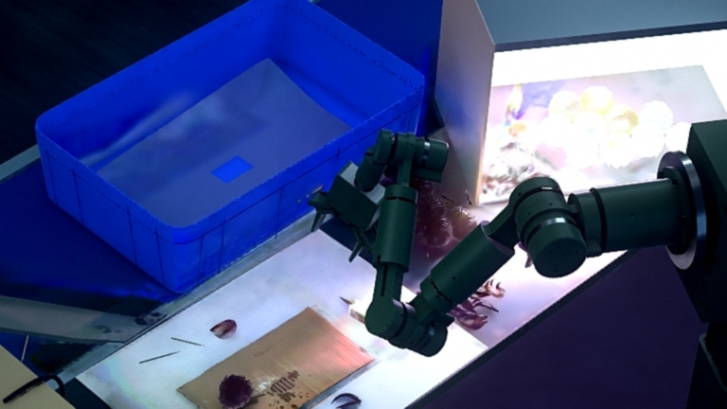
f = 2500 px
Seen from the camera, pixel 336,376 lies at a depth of fourteen feet.
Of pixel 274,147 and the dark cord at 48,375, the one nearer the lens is the dark cord at 48,375.
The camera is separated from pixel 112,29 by seventeen feet.
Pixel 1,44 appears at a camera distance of seventeen feet.
